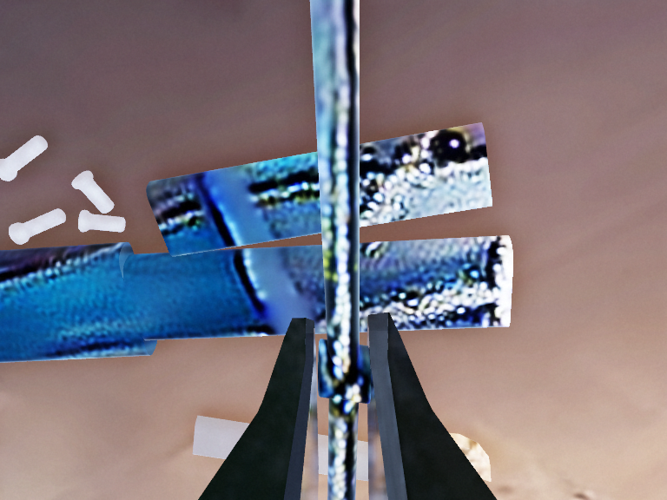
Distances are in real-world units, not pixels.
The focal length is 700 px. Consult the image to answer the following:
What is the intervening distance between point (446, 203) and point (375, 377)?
0.041 m

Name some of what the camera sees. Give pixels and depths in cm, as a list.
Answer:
- thin metal bar (343, 95): 10.9 cm
- small white fastener (87, 177): 14.9 cm

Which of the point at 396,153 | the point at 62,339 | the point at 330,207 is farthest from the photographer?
the point at 62,339

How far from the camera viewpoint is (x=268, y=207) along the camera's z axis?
0.486 ft

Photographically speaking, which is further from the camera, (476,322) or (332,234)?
(476,322)

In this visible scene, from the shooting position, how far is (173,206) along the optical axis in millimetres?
149

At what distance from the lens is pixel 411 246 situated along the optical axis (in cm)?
15.3

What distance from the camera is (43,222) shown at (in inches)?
6.14

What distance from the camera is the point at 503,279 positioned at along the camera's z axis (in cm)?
15.1

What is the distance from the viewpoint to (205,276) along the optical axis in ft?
0.508

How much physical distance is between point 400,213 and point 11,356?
0.332 ft

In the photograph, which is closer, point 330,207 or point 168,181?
point 330,207

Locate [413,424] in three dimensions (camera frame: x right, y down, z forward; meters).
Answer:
(0.013, 0.029, 0.117)

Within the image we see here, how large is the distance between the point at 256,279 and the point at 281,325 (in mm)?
14

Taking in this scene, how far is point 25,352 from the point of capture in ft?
0.557

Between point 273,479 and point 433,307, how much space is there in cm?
6.2

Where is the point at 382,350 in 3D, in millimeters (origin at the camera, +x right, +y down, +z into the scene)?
(9, 19, 133)

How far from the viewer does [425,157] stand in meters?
0.140
